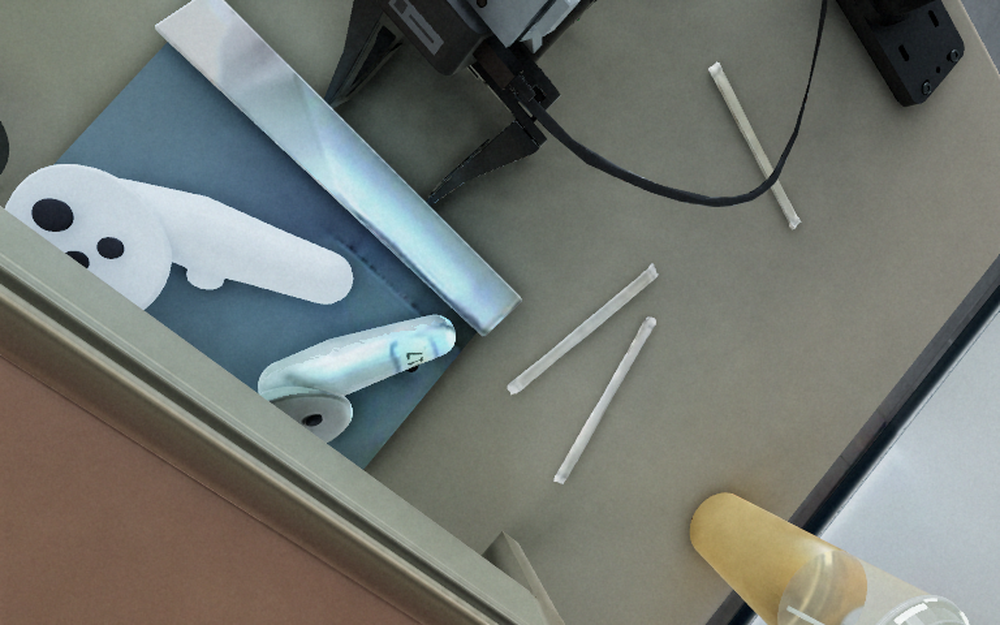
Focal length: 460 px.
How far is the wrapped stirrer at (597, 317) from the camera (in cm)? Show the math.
True size ≈ 14.4 cm
Opposite edges: (510, 391), (655, 269)
Size in pixels = √((655 − 510)² + (391 − 269)²) = 189 px
Distance from the camera = focal length × true size / size in pixels = 460 × 14.4 / 189 = 35.0 cm
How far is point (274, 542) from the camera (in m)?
0.170
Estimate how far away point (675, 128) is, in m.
0.348
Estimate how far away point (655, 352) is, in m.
0.368
